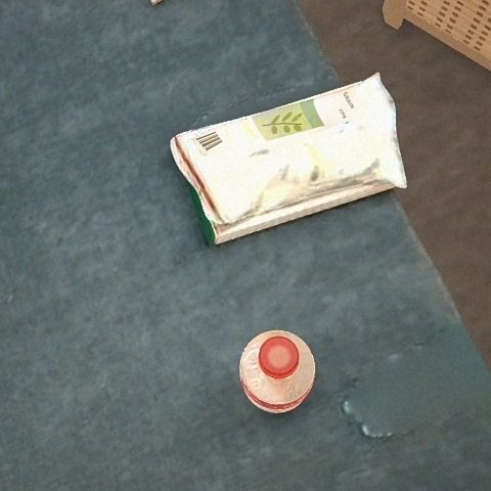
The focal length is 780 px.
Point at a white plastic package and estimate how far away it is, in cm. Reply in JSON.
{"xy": [228, 187], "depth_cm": 74.9}
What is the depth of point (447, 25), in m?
1.522
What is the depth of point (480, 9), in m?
1.421
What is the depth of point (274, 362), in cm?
57.8
